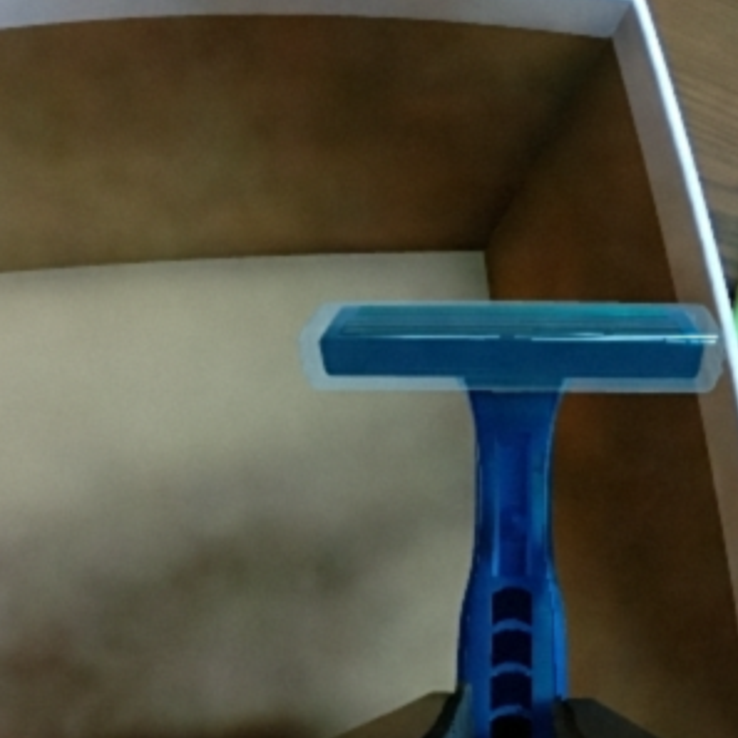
[request] Estimate the extra distance from the camera to pixel column 346, row 227 compared with pixel column 157, row 115. Tell me briefly.
[reply] by 50 millimeters
[request] Depth to pixel column 6, row 567, please. Tell me briefly.
[reply] 178 millimeters.
[request] How far away from the viewer does pixel column 520, row 421 sit? Tell me briefly.
[reply] 84 millimeters, roughly.
[request] Pixel column 545, row 714 is how far from the camera? Tell me briefly.
[reply] Roughly 74 millimeters.
[request] Straight-line distance, pixel column 157, row 115 to pixel column 207, row 704? Tell me briefly.
[reply] About 126 millimeters.
[request] the depth at pixel column 207, row 704? Tell me briefly.
[reply] Maybe 174 millimeters.
[request] distance camera pixel column 542, row 130
Tell me briefly.
[reply] Roughly 162 millimeters.
